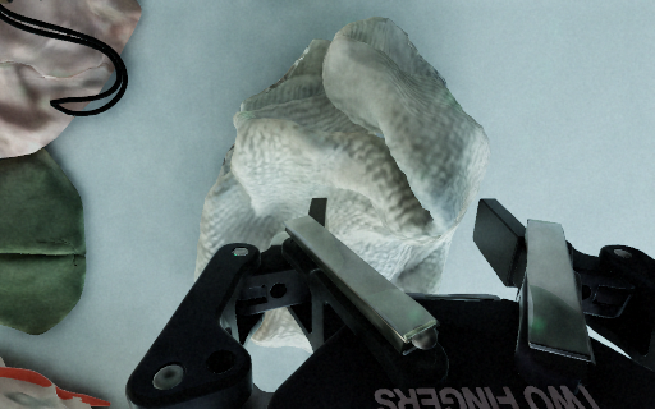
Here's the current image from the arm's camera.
[request] Is the surface at (5, 262) on the gripper's right or left side?
[reply] left
[request] how much to nudge the hand left or right for the surface at (119, 0)
[reply] 15.6 cm left
[request] the surface at (24, 378) relative to the jaws, all three axes please
[reply] 24.9 cm left; 14.7 cm down; 2.6 cm forward
[request] From the hand camera, give the surface at (119, 0)'s vertical offset from the gripper centerline.
[reply] 9.4 cm up
[request] Compute the distance along the gripper's forward axis from the finger tips to the surface at (119, 0).
[reply] 8.2 cm
[request] how far ahead along the gripper direction is the surface at (5, 262)
[reply] 3.4 cm
